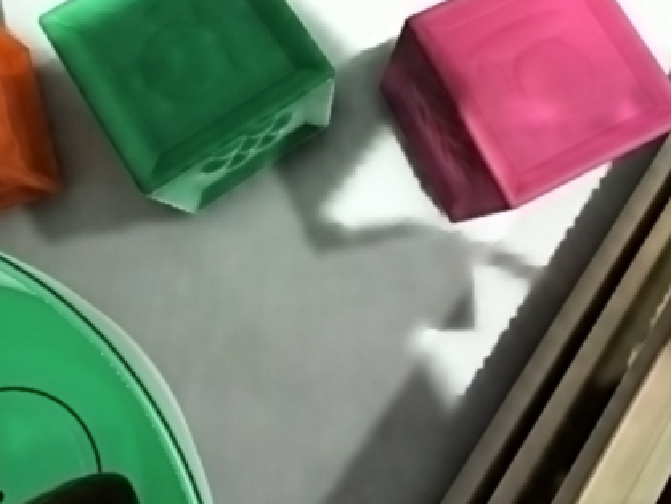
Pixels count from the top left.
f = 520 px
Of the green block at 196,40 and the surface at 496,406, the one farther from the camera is the surface at 496,406.
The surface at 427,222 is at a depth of 17.7 cm.
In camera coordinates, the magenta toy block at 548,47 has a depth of 12.4 cm.
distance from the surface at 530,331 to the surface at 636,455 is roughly 5.7 cm
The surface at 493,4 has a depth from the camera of 12.4 cm.
